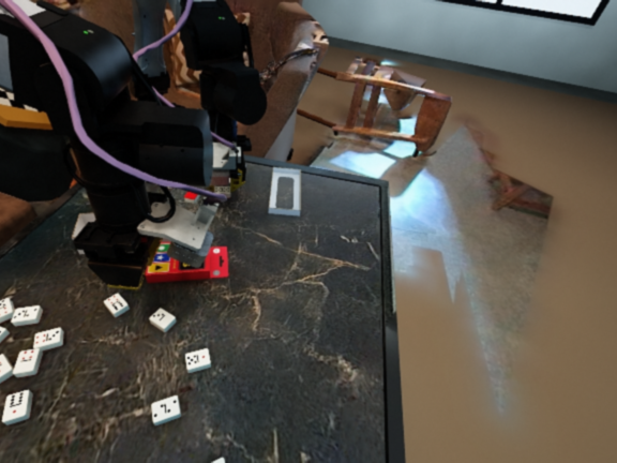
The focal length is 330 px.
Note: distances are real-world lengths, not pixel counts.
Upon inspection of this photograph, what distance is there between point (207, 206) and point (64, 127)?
0.154 meters

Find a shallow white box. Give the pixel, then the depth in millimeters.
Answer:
(287, 198), 695 millimeters

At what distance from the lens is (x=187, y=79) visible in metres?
1.375

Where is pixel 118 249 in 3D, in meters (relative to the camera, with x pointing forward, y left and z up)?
(0.340, 0.204, -0.019)

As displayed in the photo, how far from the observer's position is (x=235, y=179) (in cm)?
59.0

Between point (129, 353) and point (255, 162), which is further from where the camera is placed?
point (255, 162)

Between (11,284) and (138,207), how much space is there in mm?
315

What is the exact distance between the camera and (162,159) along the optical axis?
0.962 feet

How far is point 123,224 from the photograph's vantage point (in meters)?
0.336

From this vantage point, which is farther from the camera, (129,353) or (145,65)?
(145,65)

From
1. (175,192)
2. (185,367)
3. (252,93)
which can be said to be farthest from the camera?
(175,192)

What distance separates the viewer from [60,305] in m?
0.446

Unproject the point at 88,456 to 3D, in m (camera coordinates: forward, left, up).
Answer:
(0.331, 0.231, -0.235)

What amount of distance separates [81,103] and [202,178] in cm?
10.9

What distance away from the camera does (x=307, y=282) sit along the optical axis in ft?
1.775

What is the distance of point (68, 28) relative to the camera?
24.2 cm

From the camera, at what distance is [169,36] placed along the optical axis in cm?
41.7

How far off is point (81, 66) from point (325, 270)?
16.86 inches
